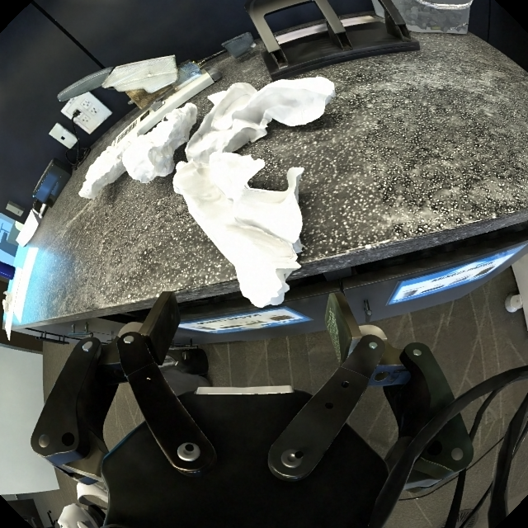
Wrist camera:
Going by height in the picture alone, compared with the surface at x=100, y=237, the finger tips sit lower.
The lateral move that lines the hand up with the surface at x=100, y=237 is 28.2 centimetres to the left.
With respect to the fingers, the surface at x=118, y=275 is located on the left.
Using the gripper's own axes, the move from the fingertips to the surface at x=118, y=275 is 19.7 centimetres to the left, 6.7 centimetres down and 13.7 centimetres forward.
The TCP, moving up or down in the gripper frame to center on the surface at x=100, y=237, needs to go 3.9 centimetres down.
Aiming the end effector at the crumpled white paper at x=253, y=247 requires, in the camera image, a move up.
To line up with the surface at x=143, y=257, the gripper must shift left.
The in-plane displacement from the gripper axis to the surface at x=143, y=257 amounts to 14.8 centimetres to the left and 4.1 centimetres down.
